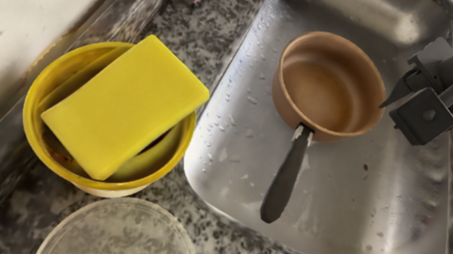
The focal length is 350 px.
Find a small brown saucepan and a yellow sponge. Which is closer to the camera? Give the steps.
Small brown saucepan: at (331, 97), depth ~ 61.4 cm
Yellow sponge: at (108, 107), depth ~ 26.0 cm
Depths: 26.0 < 61.4
Answer: yellow sponge
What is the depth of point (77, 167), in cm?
26.7
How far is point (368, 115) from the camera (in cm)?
56.9
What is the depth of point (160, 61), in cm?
27.5
